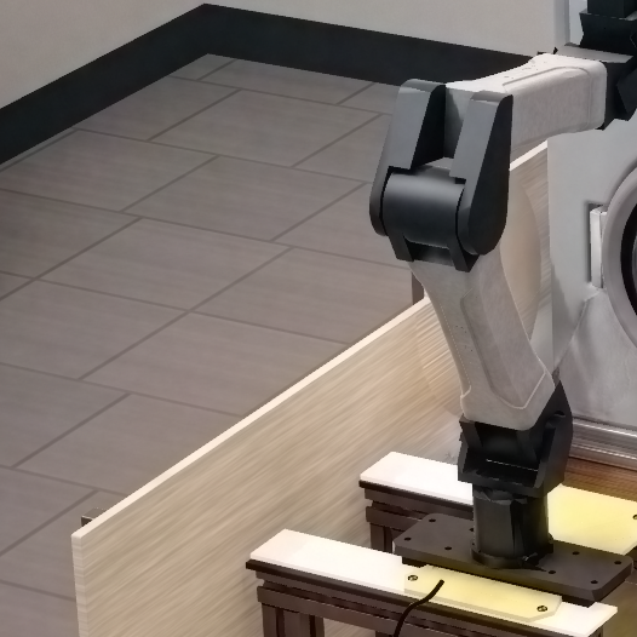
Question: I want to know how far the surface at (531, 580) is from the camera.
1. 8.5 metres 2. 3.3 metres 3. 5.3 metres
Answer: 2.

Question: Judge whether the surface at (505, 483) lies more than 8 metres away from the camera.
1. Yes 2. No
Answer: 2.

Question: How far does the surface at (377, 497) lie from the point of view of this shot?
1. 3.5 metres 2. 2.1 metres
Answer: 1.

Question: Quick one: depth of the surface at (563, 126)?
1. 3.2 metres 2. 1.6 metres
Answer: 1.

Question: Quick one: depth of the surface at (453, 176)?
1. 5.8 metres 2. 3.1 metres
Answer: 2.

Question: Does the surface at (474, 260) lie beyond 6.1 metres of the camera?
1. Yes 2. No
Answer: 2.

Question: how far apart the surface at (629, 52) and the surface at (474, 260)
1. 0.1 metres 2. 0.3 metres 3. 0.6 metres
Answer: 2.

